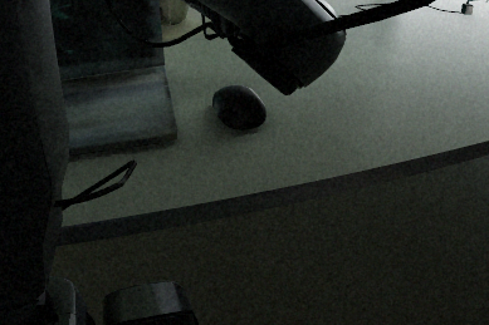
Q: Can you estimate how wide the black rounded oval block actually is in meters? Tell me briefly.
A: Best guess: 0.057 meters.
